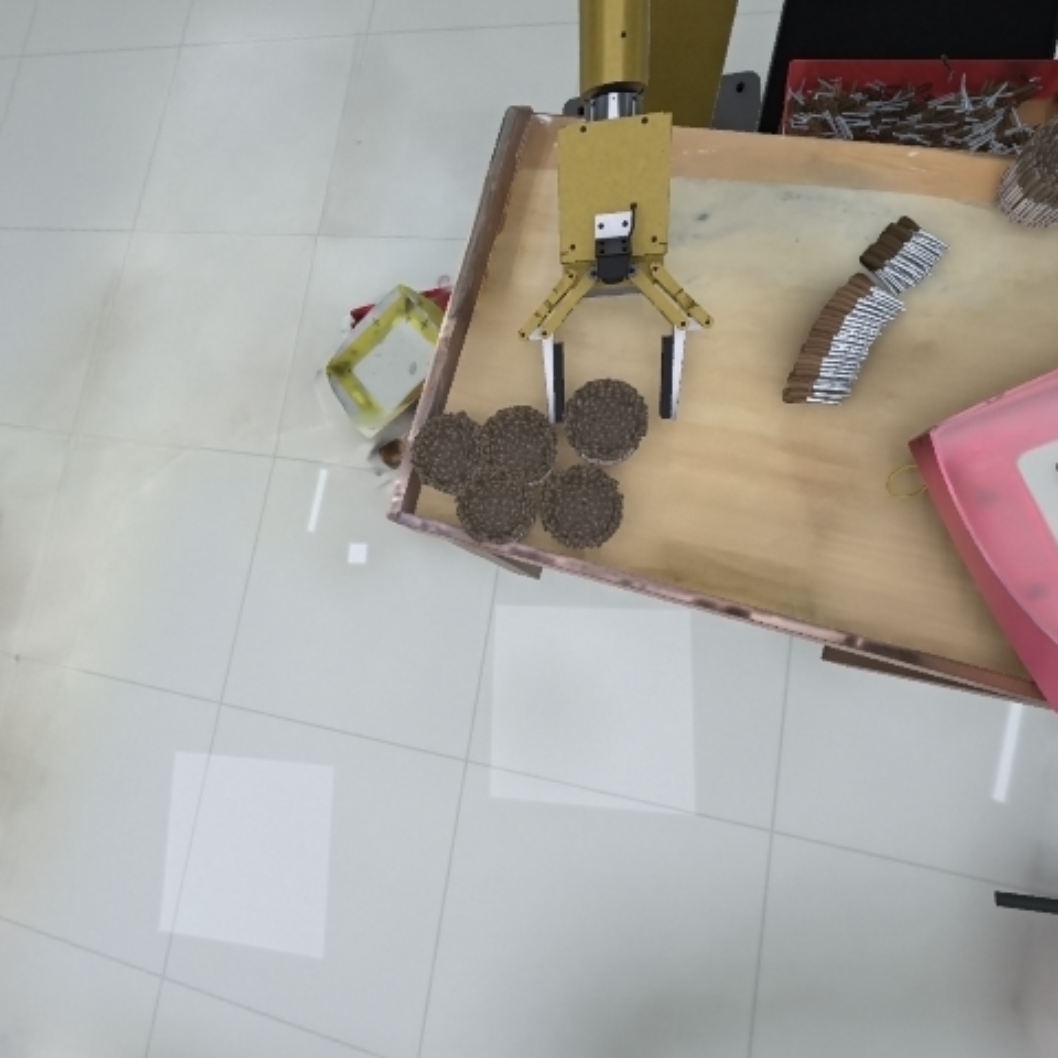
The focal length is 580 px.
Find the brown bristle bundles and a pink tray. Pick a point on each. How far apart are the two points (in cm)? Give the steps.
Brown bristle bundles: pixel (512, 516), depth ~ 51.4 cm
Pink tray: pixel (1041, 611), depth ~ 41.7 cm
Offset across the image ~ 37.9 cm
Depth offset = 51.4 - 41.7 = 9.7 cm
Total distance = sqrt(offset across the image**2 + depth offset**2) = sqrt(37.9**2 + 9.7**2) = 39.1 cm
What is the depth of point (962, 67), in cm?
68.3
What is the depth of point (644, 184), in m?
0.436
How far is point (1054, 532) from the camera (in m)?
0.422
